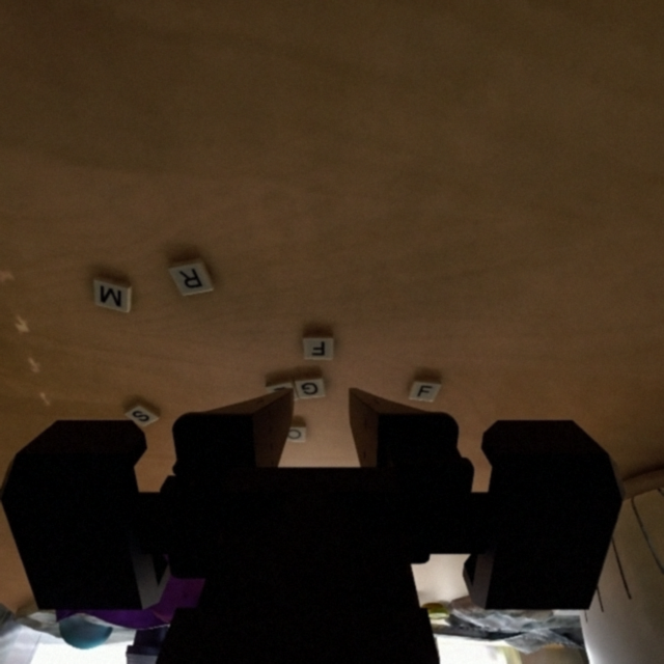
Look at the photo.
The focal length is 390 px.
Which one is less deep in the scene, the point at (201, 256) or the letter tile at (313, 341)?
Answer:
The point at (201, 256)
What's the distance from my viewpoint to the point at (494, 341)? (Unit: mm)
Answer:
241mm
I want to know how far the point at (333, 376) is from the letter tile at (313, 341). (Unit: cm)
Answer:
3.6cm
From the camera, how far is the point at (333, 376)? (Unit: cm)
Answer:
26.1cm
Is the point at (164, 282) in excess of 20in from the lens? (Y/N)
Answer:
N
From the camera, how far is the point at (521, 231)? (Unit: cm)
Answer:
19.6cm
